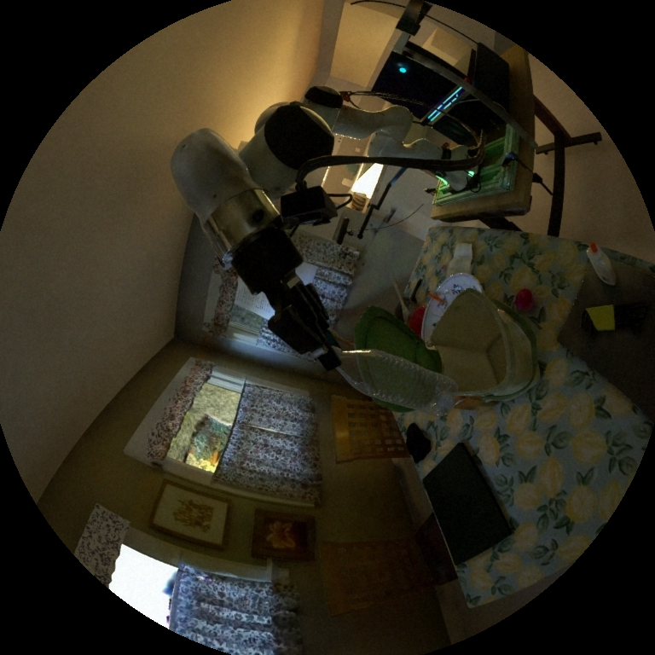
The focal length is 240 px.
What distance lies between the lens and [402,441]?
1.158 m

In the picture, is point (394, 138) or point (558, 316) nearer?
point (558, 316)

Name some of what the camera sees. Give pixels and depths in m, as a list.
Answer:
- clear plastic bottle [405, 385]: 0.278 m
- dark laptop [449, 484]: 0.535 m
- chair [437, 553]: 0.654 m
- black cloth [421, 449]: 0.708 m

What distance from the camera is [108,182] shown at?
676 millimetres

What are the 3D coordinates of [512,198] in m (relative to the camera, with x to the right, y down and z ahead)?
(0.583, -0.408, 0.500)

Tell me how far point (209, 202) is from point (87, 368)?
1604mm

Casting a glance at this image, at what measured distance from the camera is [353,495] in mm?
1371

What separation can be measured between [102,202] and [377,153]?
1371 millimetres

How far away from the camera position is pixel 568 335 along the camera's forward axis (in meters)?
0.333

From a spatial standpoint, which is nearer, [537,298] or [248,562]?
[537,298]

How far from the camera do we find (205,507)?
0.921m

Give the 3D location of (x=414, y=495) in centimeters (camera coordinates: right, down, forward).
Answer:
(68.9, 133.5, 145.2)

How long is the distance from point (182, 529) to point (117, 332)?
4.436 feet

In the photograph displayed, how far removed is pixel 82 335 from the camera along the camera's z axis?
83.4cm

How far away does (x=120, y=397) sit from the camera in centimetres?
128.0

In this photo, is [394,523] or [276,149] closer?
[276,149]

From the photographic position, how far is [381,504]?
1337mm

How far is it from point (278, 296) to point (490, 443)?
2.140 ft
